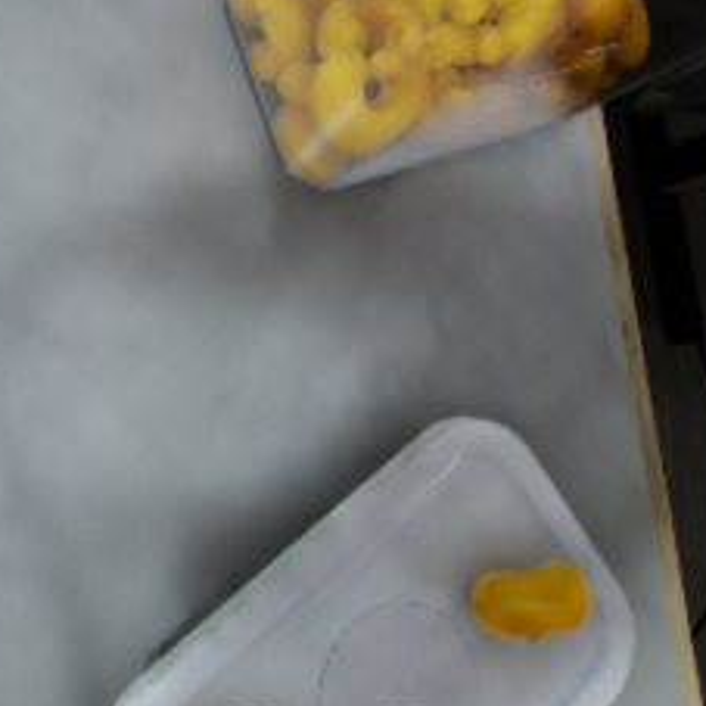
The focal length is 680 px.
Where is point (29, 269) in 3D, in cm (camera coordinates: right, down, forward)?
(-10.4, -2.9, 20.7)

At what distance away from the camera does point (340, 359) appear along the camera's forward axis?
0.246m

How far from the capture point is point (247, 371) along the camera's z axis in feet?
0.766

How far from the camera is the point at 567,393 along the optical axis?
28.3 centimetres

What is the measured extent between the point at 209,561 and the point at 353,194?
0.137 m

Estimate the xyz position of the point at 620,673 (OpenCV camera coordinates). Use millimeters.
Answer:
(86, 101, 246)

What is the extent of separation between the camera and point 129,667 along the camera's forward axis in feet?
0.714

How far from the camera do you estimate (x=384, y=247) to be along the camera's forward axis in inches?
10.01

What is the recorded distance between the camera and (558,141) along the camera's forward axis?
286 mm

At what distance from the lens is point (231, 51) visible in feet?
0.766

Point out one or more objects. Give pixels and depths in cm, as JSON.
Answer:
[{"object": "puff", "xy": [527, 608], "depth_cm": 20.6}]

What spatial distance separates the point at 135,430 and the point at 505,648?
13.6 cm

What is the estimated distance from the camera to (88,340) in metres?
0.214
